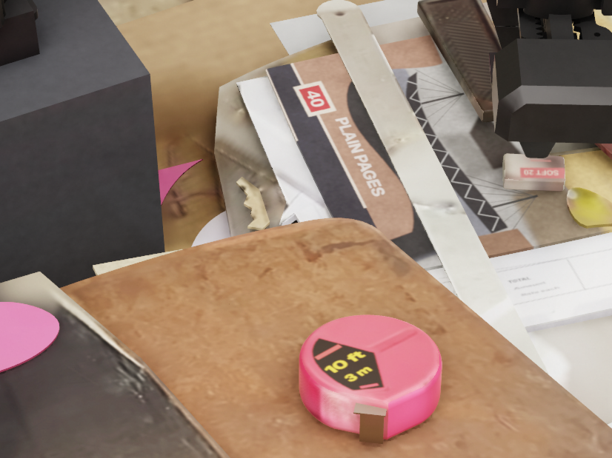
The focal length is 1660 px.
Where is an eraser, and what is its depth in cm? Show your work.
Pixel: (527, 173)
Edges: (502, 171), (565, 174)
Size in the image = sqrt((565 - 502)^2 + (174 - 171)^2) = 63 px
True size: about 3.2 cm
Depth = focal length * true size / size in the image = 1660 * 3.2 / 63 = 84.3 cm
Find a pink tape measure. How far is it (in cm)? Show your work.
Pixel: (388, 361)
Edges: (299, 379), (441, 379)
Size in the image = 441 - 299 = 142 px
True size: about 5.5 cm
Depth = focal length * true size / size in the image = 1660 * 5.5 / 142 = 64.3 cm
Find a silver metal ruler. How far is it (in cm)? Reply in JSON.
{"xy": [415, 177], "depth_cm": 87.5}
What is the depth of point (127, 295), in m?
0.717
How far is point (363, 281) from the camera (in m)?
0.722
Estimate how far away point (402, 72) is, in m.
0.938
